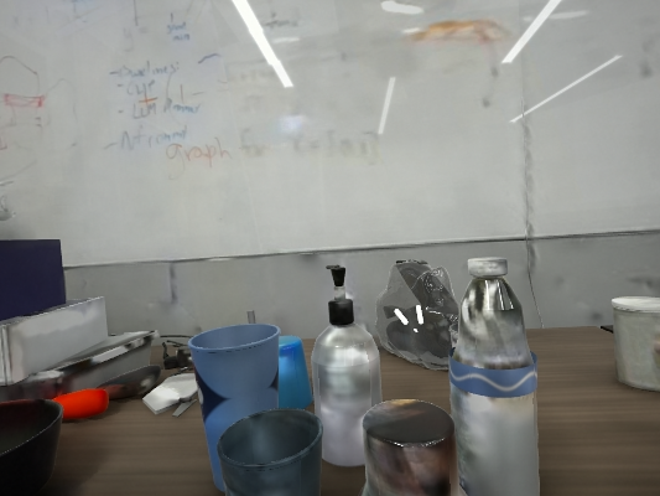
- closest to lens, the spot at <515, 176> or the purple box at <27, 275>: the purple box at <27, 275>
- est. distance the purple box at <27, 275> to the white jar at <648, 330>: 33.4 inches
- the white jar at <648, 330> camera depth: 17.8 inches
